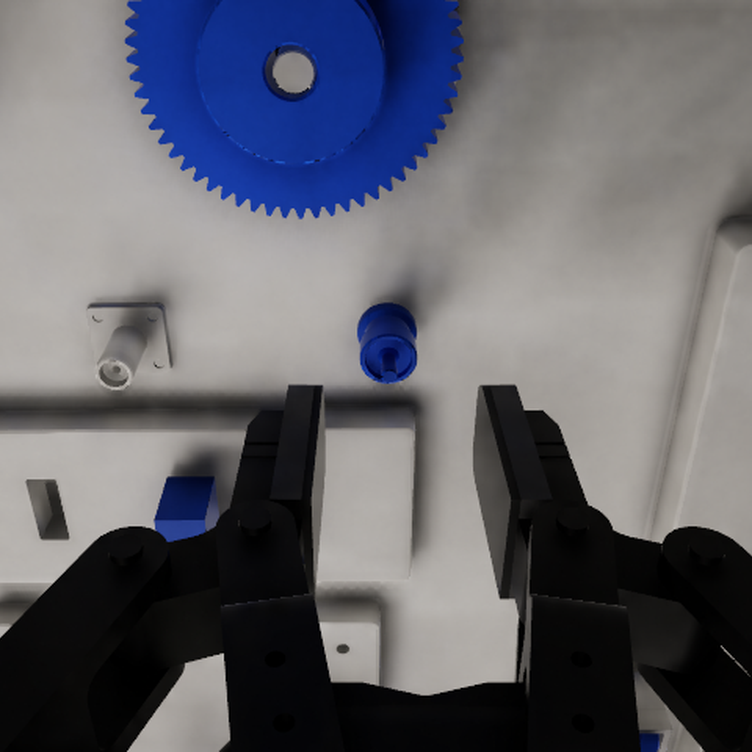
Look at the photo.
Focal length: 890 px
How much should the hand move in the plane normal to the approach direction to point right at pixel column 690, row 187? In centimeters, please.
6.2 right, 3.7 up
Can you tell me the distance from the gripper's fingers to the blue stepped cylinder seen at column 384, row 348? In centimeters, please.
2.8
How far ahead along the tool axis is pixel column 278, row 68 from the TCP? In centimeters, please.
2.2
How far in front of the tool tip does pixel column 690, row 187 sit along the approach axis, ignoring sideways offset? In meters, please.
0.041
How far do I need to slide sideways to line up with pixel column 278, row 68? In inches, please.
0.9 left
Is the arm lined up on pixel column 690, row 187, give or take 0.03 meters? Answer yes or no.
no
